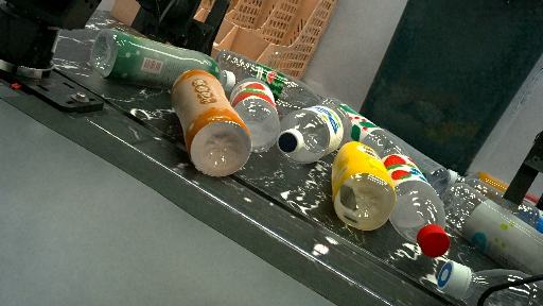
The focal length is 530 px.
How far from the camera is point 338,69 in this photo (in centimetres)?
125.0

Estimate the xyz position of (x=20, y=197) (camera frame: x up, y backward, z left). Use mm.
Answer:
(-31, -375, 178)

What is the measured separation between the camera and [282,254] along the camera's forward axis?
1.519ft

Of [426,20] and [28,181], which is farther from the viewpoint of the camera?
[426,20]

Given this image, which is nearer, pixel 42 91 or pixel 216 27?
pixel 42 91

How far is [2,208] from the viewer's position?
354 millimetres

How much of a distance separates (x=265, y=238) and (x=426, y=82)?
1.792 ft

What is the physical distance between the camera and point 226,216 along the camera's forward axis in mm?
483

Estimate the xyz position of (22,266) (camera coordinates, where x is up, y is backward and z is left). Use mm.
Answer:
(-67, -313, 148)

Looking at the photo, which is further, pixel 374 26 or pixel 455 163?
pixel 374 26

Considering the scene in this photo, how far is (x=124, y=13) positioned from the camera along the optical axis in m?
1.045

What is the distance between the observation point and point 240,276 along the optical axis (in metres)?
0.403

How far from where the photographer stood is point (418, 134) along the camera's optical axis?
0.923 m

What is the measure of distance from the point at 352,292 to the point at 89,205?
0.753 feet

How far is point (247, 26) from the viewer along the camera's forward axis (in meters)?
1.249

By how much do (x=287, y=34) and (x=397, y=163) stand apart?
2.116ft

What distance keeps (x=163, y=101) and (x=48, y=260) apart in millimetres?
405
